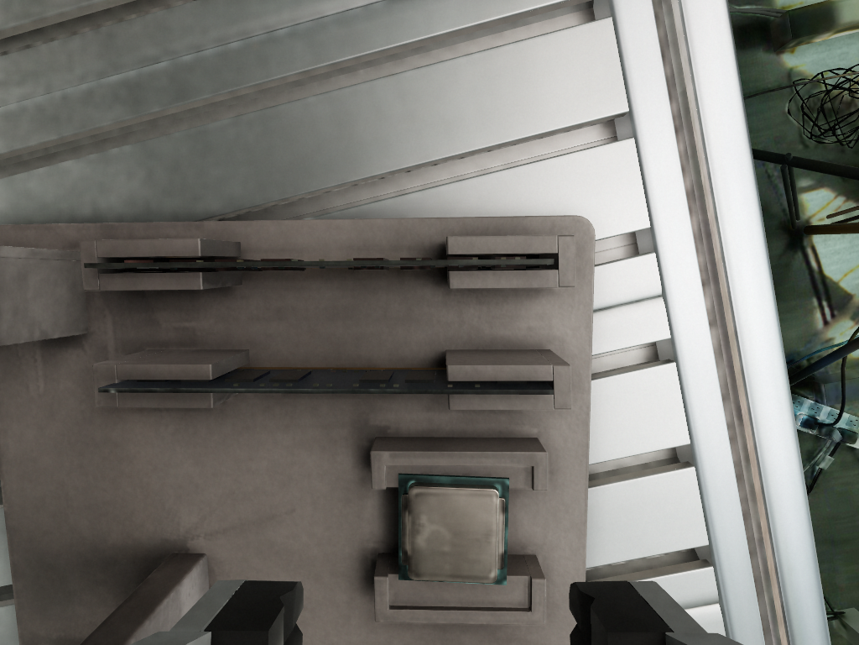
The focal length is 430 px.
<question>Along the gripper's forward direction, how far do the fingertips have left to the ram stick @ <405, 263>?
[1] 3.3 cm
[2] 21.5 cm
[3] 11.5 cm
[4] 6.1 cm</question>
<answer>1</answer>
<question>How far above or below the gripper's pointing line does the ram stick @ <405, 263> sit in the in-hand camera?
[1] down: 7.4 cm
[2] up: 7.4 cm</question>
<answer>2</answer>
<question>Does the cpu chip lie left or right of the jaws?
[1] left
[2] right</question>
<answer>2</answer>
